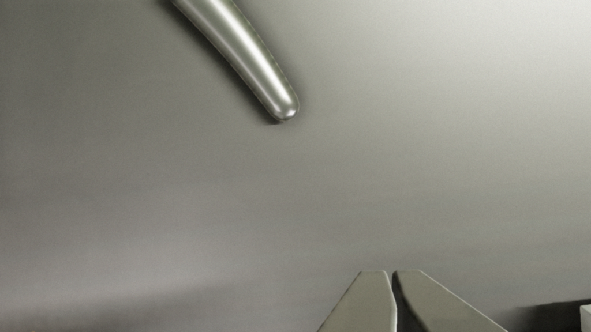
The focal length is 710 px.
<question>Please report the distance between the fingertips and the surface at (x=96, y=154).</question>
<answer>around 0.100m</answer>
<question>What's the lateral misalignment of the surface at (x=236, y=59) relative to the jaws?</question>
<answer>0.030m left</answer>
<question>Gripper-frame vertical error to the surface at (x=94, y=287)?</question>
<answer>0.038m down</answer>
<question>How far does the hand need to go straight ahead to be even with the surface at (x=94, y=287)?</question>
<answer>around 0.069m</answer>
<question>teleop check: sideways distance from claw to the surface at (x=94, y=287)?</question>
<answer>0.069m left</answer>
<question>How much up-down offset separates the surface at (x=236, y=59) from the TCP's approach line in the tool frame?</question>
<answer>0.023m up</answer>
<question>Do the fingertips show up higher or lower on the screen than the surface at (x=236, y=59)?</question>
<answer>lower</answer>
